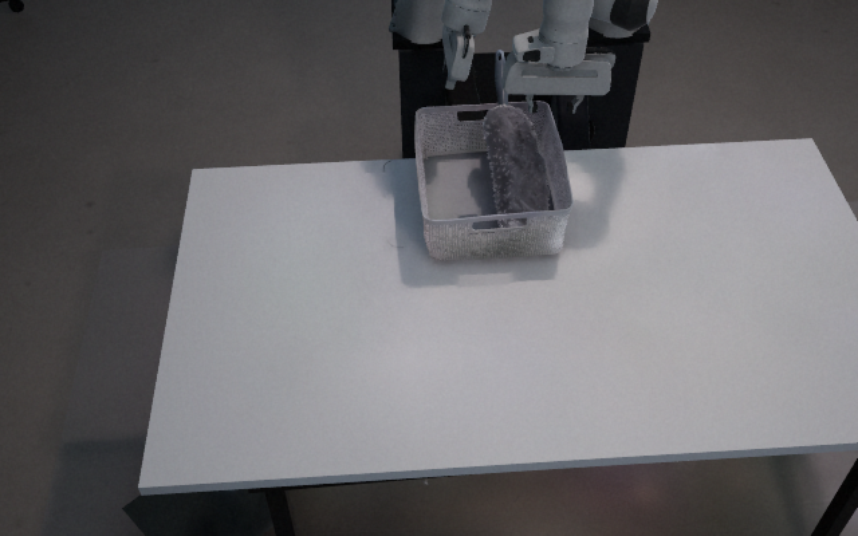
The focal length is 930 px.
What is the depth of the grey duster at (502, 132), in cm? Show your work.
True span ≈ 10.5 cm
Opposite edges: (484, 135), (534, 128)
Apparent span = √((534 - 484)² + (135 - 128)²) = 50 px
Depth = focal length · true span / apparent span = 930 · 10.5 / 50 = 195.3 cm
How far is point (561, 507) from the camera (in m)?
2.274
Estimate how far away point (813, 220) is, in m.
1.870
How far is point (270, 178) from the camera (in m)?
1.971
